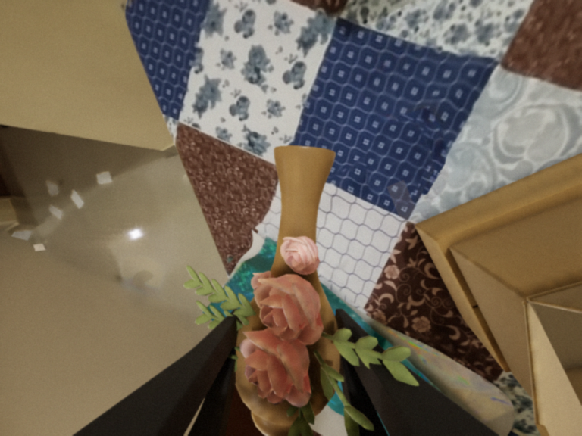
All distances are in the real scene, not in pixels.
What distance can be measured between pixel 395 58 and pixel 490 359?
0.42 metres

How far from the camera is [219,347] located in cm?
7.2

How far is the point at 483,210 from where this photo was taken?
238mm

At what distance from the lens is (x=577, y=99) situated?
248 mm

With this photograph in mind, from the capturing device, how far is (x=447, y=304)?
315mm

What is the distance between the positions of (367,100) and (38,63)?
680mm

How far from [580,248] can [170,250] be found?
1.49 m

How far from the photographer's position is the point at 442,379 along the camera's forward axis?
330 millimetres

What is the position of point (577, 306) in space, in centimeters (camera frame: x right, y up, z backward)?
(11.0, -3.4, -8.7)

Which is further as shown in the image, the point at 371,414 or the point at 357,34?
the point at 357,34

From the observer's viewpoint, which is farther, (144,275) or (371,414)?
(144,275)

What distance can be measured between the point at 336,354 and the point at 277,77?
1.153 feet

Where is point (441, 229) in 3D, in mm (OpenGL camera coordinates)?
(161, -13, -244)

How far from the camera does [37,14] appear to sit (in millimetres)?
396

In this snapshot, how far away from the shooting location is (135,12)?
370 millimetres

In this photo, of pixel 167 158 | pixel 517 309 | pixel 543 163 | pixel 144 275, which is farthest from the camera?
pixel 144 275

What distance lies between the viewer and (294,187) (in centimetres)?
8.4
